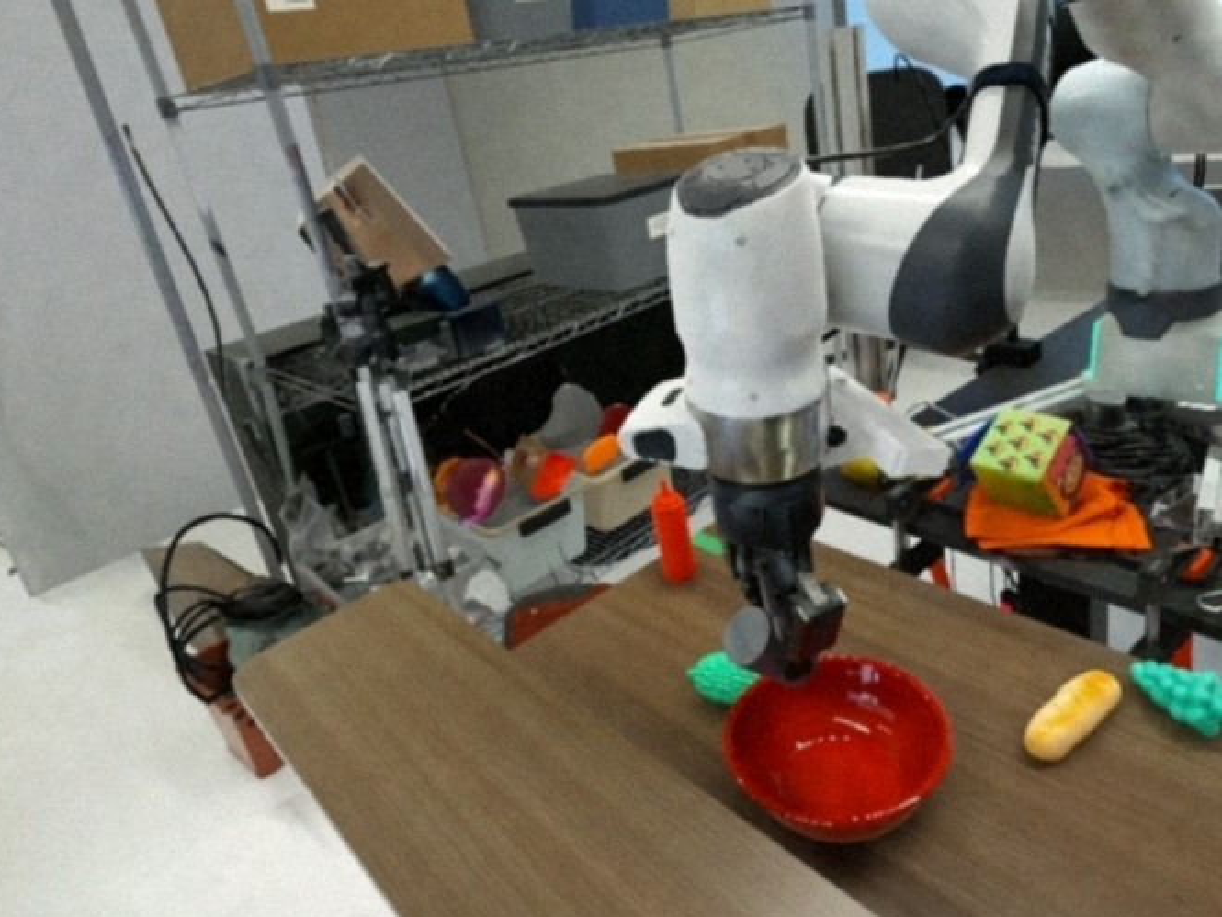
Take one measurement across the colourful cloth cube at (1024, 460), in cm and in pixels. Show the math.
Physical span: about 10.4 cm
Edge pixels: (1013, 508), (1036, 413)
Span in pixels = sqrt((1036 - 1013)^2 + (508 - 413)^2) = 98 px
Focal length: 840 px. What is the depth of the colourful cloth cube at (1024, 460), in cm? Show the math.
Depth = focal length * physical span / span in pixels = 840 * 10.4 / 98 = 89.1 cm
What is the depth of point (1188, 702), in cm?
60.1
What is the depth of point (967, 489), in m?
0.948
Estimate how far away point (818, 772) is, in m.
0.622
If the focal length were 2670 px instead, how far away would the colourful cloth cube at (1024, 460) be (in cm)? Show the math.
Depth = focal length * physical span / span in pixels = 2670 * 10.4 / 98 = 283.3 cm
